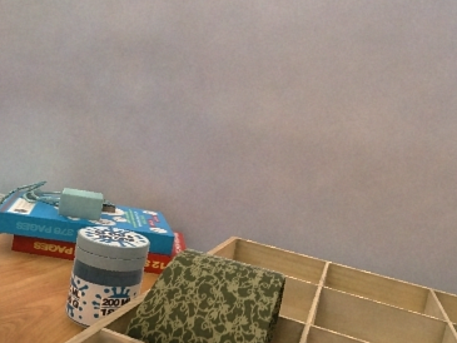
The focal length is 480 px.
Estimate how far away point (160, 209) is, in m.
0.704
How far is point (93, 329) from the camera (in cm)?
27.2
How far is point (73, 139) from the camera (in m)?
0.751
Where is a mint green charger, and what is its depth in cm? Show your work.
Pixel: (85, 202)
Opposite edges: (60, 201), (115, 209)
Size in pixels = √((115 − 60)² + (209 − 201)²) = 56 px
Real size ≈ 6.3 cm
Depth = focal length × real size / size in pixels = 480 × 6.3 / 56 = 54.0 cm
